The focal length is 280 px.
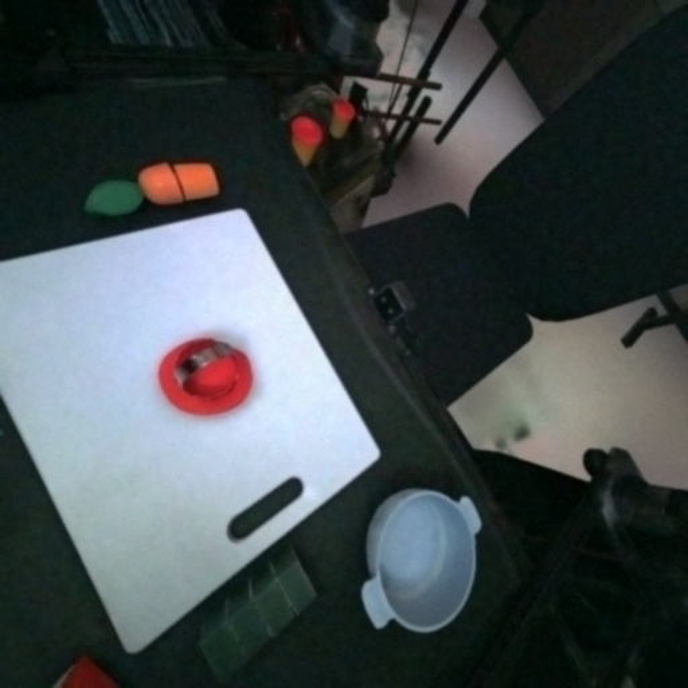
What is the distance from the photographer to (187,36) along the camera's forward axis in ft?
1.34

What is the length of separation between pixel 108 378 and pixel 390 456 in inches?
12.45

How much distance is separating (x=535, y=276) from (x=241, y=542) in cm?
82.1

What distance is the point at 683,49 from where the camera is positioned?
442 millimetres

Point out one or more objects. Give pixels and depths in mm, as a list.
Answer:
- white cutting board [184, 479]: 264 mm
- steel biscuit cutter [191, 364]: 220 mm
- dark green block [254, 636]: 229 mm
- toy carrot [164, 191]: 305 mm
- light blue bowl [436, 569]: 326 mm

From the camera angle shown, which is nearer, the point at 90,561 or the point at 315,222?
the point at 90,561

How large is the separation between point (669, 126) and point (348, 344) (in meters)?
0.68

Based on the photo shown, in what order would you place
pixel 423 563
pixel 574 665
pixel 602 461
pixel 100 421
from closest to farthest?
pixel 100 421
pixel 423 563
pixel 574 665
pixel 602 461

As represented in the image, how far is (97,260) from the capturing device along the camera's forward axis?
0.29 m

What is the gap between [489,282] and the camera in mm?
719

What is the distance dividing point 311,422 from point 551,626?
43.3cm

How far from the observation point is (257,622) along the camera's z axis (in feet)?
0.76

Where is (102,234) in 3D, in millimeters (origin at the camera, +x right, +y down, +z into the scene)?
(-261, -119, 301)

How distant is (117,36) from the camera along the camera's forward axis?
1.208 ft

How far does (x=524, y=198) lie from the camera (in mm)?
664

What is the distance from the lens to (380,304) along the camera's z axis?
0.38 meters

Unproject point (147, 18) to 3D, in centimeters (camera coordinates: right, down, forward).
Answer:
(-27.9, -46.2, 39.3)

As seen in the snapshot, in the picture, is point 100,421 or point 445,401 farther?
point 445,401
